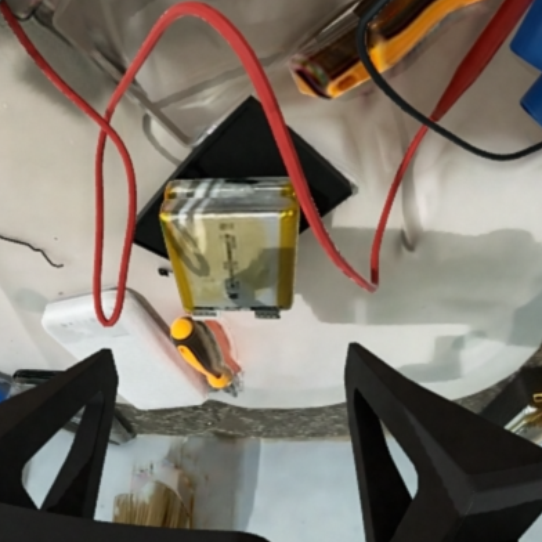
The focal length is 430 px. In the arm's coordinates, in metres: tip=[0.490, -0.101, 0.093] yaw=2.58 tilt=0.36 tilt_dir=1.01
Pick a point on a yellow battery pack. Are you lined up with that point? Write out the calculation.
Yellow battery pack: at (227, 231)
Going straight down, the gripper lands at: (233, 240)
Error right in the image ≈ -0.002 m
Error up in the image ≈ 0.005 m
Image right, in the arm's axes = (cos(yaw), sin(yaw)) = (cos(2.58), sin(2.58)) = (-0.846, 0.533)
Image up, in the arm's axes = (-sin(yaw), cos(yaw)) = (-0.533, -0.846)
Move = error right × image right + error up × image up = -0.002 × (-0.846, 0.533) + 0.005 × (-0.533, -0.846) = (-0.001, -0.005) m
Target = tip + move = (0.490, -0.101) + (-0.001, -0.005) = (0.489, -0.106) m
Distance to move = √((-0.001)² + (-0.005)²) = 0.005 m
Lined up (within 0.02 m)? 0.005 < 0.02, so yes
